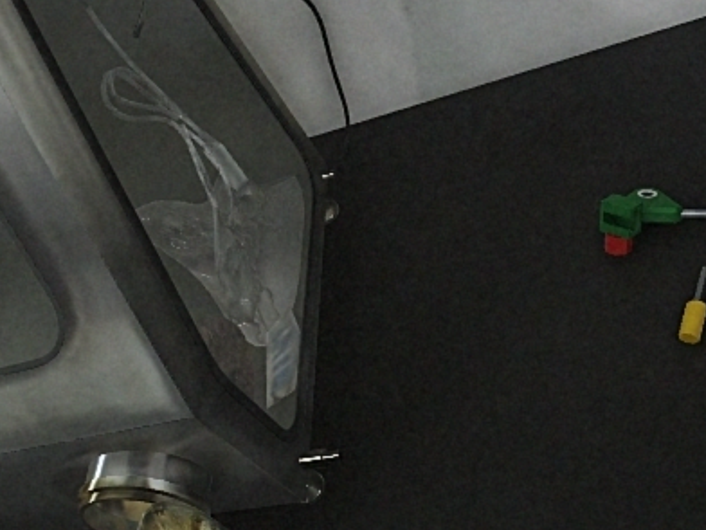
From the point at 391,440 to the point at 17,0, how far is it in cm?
53.8

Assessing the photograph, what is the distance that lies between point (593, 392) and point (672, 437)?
83 millimetres

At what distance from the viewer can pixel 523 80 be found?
1071 millimetres

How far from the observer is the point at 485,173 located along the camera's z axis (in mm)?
1006

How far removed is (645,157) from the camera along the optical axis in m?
0.918

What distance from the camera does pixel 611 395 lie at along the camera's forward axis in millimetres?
776

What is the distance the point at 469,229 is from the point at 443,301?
0.100 meters

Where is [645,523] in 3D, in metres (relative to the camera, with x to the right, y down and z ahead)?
(0.248, 0.220, 0.698)

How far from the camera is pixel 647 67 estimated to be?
39.06 inches

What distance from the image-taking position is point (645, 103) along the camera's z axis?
96.2cm

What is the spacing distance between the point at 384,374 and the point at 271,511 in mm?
192

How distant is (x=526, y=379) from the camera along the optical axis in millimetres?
823

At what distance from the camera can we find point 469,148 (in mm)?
1043

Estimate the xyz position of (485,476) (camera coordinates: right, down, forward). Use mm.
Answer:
(126, 203, 782)

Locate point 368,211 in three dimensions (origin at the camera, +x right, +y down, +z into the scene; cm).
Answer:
(1.9, -6.8, 105.6)

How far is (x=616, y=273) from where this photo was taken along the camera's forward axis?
85.0cm

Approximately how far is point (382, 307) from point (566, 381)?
239 millimetres
